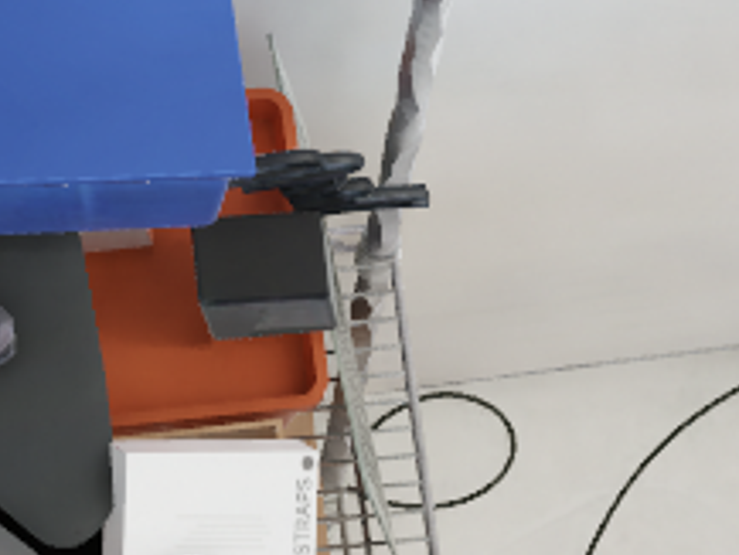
<question>The dark grey box at pixel (277,260): more than 500 centimetres from the lens or not? True or false?</question>
<answer>false</answer>
<question>Point (199,120): more than 400 centimetres from the lens or not? True or false?</question>
<answer>false</answer>
<question>The white carton at pixel (229,519): more than 200 centimetres from the lens or not? True or false?</question>
<answer>true</answer>
<question>Point (553,423): more than 200 centimetres from the lens or not? True or false?</question>
<answer>true</answer>
<question>Point (539,553): more than 310 centimetres from the lens or not? True or false?</question>
<answer>true</answer>
<question>Point (481,519): more than 800 centimetres from the lens or not? True or false?</question>
<answer>false</answer>
<question>Range to point (134,505)? (Unit: centimetres)</question>
<answer>301</answer>
<question>Report the depth value at point (219,529). (Unit: centimetres)</question>
<answer>303</answer>
